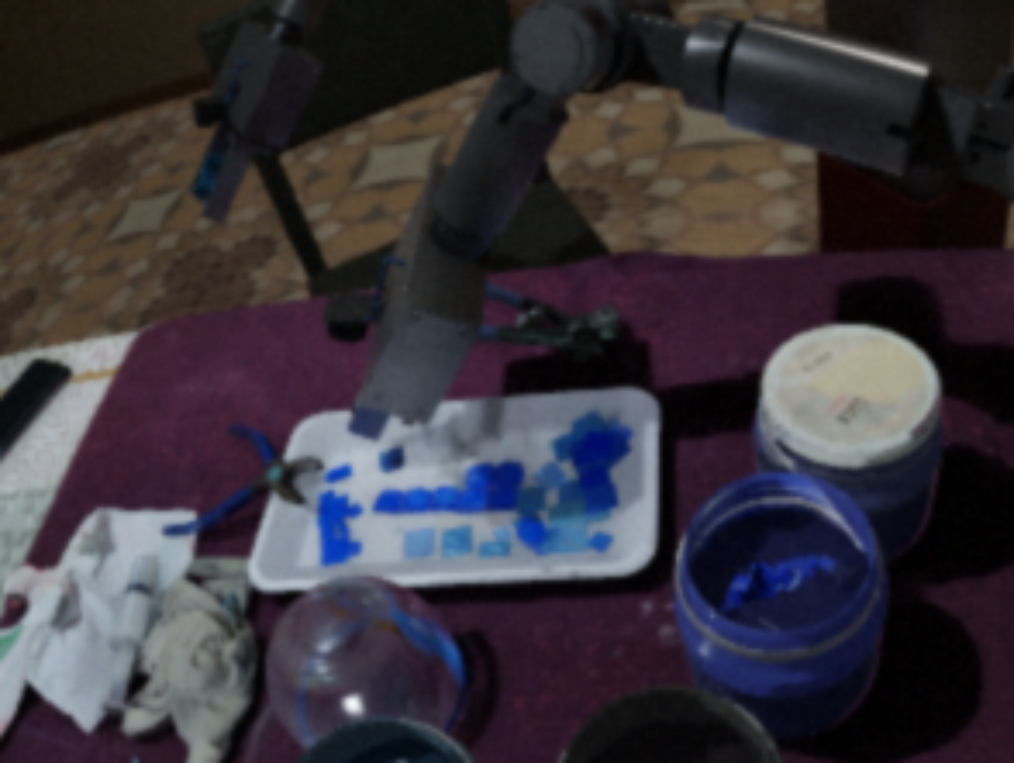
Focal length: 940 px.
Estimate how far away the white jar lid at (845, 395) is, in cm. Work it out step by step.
True size ≈ 9.6 cm
Edges: (763, 395), (941, 395)
Size in pixels = 941 - 763 = 178 px
Distance = focal length * true size / size in pixels = 940 * 9.6 / 178 = 50.7 cm
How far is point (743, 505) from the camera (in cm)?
48.6
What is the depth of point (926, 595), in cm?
54.3
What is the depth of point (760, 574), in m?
0.48
